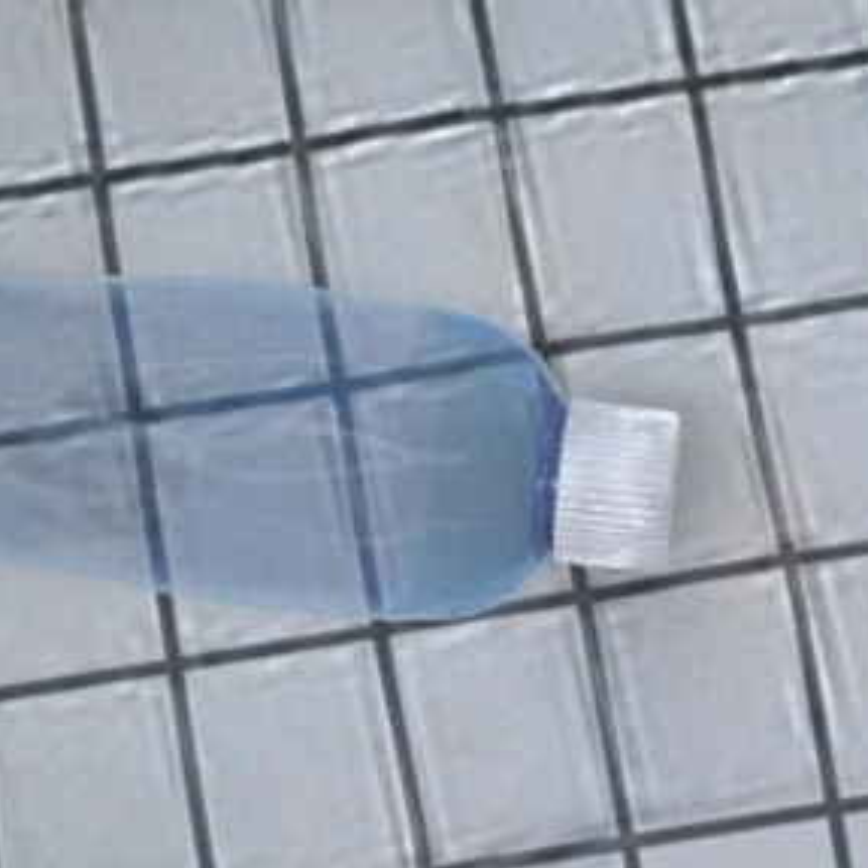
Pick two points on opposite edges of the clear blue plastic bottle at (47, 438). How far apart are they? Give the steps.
Real span: about 4.9 cm
Edge pixels: (33, 568), (66, 275)
Span in the image = sqrt((66 - 33)^2 + (568 - 275)^2) = 295 px
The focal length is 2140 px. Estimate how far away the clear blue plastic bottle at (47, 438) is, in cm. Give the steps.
Depth = focal length * real span / span in the image = 2140 * 4.9 / 295 = 35.5 cm
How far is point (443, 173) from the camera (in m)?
0.409
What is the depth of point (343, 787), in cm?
39.4
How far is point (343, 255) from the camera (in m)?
0.406
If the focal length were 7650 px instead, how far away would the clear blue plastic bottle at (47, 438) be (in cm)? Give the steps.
Depth = focal length * real span / span in the image = 7650 * 4.9 / 295 = 127.1 cm
